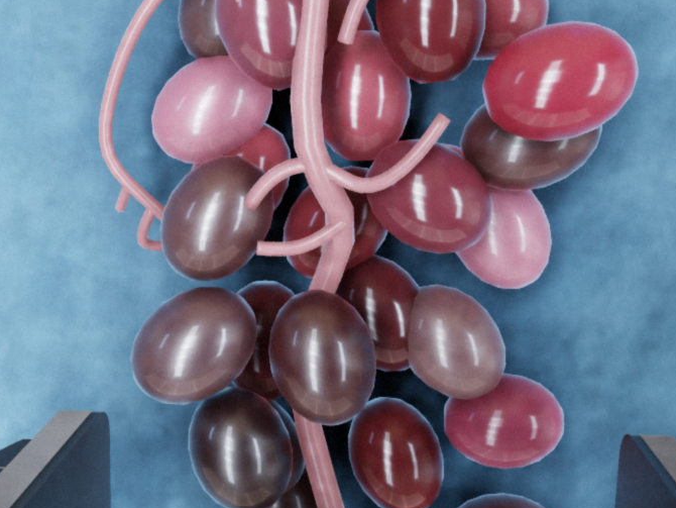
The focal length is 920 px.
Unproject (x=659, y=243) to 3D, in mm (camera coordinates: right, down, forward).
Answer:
(60, -2, 172)

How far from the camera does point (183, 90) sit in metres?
0.15

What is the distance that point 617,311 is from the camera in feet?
0.57

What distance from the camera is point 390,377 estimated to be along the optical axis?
17.8cm

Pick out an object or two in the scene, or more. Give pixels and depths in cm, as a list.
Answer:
- dark red grapes [434,329]: 15.4 cm

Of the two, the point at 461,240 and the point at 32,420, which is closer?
the point at 461,240

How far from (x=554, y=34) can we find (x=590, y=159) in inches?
1.74

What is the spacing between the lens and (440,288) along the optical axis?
159 mm

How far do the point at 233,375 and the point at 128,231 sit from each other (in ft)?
0.15

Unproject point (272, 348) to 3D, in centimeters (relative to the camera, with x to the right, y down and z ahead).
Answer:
(-1.0, 1.5, 14.2)

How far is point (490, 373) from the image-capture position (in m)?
0.16

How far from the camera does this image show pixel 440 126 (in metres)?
0.14

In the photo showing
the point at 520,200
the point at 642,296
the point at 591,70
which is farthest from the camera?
the point at 642,296

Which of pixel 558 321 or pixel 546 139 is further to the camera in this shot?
pixel 558 321

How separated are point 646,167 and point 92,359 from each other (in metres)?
0.11

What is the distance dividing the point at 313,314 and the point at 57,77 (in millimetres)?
70

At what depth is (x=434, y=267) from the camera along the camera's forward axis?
174 mm

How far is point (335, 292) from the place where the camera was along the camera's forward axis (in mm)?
159
